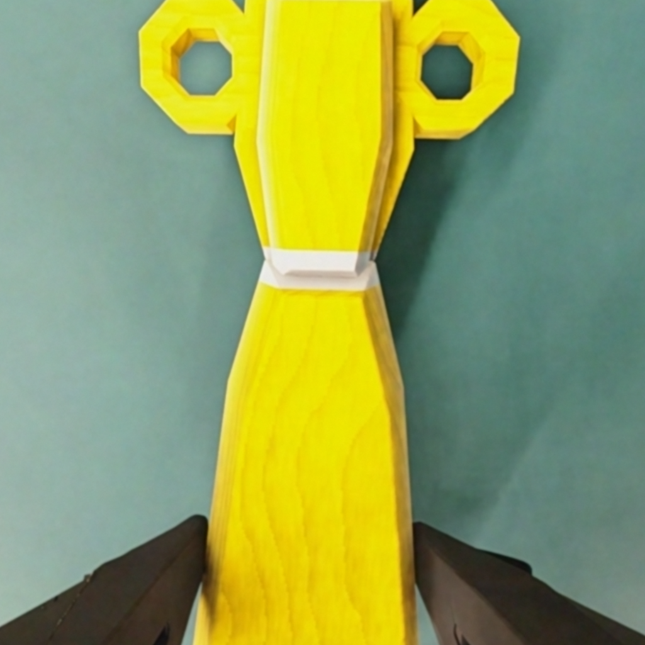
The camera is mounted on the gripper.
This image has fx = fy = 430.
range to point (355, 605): 8.2 centimeters
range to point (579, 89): 10.4 centimeters
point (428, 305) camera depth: 12.1 centimeters
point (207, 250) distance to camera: 11.3 centimeters
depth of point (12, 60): 9.6 centimeters
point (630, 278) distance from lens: 12.1 centimeters
